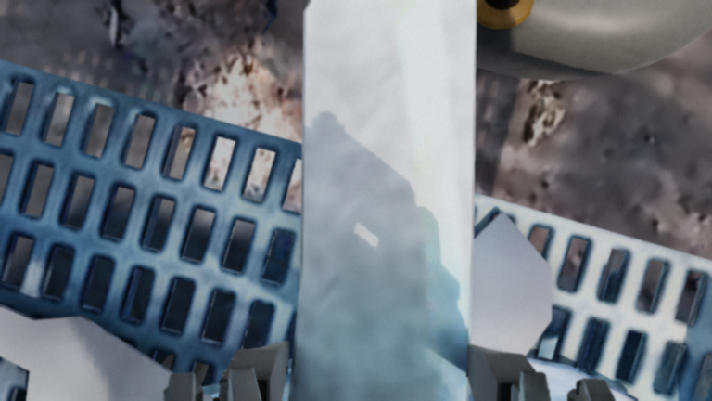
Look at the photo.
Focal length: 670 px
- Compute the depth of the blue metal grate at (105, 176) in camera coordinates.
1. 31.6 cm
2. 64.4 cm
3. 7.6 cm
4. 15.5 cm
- 1. 31.6 cm
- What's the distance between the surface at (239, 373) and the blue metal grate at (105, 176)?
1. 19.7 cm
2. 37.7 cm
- 1. 19.7 cm
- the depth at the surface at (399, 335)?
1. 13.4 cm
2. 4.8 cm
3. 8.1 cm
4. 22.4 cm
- 4. 22.4 cm
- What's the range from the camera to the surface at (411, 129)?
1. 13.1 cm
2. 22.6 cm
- 2. 22.6 cm
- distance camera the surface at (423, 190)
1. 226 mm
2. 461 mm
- 1. 226 mm
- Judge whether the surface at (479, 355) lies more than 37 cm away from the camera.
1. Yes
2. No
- 2. No
